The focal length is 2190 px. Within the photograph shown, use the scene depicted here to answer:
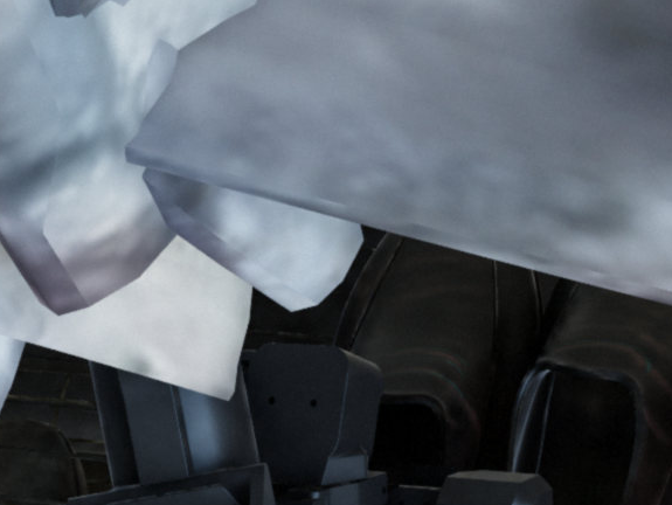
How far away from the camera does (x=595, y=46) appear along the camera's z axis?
0.739 meters

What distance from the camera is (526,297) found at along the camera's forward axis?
1.100 m

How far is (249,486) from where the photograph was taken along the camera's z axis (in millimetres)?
801

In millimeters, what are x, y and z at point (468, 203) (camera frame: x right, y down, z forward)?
(41, -15, 683)

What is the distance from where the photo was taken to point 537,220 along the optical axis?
2.268 ft

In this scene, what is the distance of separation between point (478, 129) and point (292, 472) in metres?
0.234

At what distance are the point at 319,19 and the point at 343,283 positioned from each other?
77.7cm

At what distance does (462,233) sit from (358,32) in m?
0.075

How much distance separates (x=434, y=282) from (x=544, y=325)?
0.059 metres

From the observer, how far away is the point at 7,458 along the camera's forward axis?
1355mm

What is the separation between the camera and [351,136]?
0.677 m

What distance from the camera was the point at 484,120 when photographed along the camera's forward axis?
701 millimetres

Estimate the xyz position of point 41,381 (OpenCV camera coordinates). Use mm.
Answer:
(-214, 94, 1598)

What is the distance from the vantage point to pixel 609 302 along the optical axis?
1.063 m

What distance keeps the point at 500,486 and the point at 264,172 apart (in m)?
0.262

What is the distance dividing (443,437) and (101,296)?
0.356m

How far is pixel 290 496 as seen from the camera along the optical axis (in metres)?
0.870

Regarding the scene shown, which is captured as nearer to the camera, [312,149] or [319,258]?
[312,149]

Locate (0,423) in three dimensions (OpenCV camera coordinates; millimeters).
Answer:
(-211, 108, 1380)
